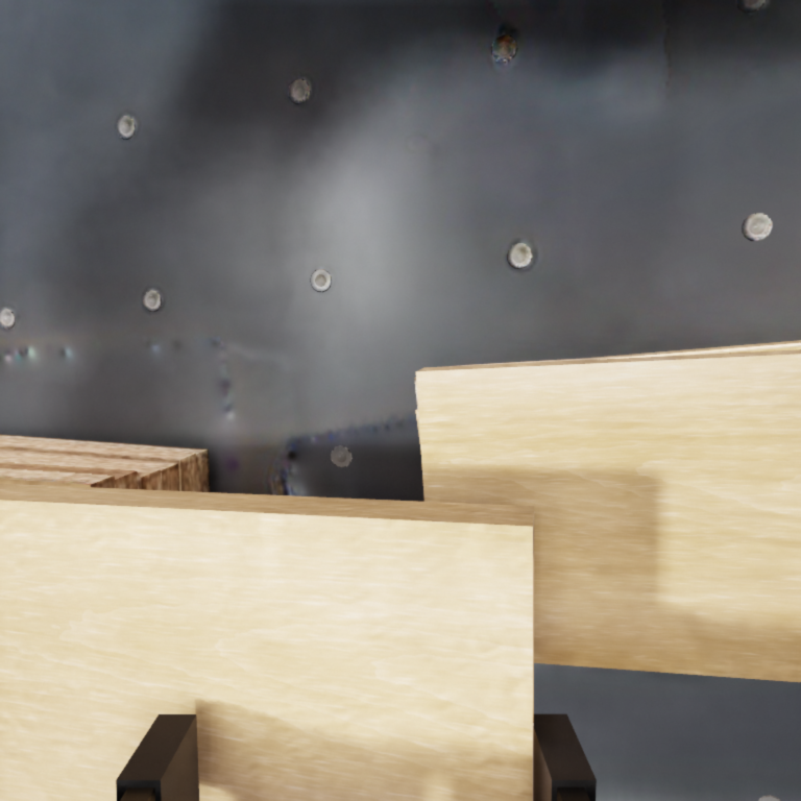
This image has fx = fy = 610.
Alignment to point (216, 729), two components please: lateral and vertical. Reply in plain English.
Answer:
Move 2.9 centimeters left and 0.2 centimeters up to align with point (216, 729).
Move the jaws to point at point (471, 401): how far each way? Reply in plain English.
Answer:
Slide 2.7 centimeters right and 6.0 centimeters up.
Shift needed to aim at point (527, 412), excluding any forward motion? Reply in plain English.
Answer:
Move 4.2 centimeters right and 5.7 centimeters up to align with point (527, 412).
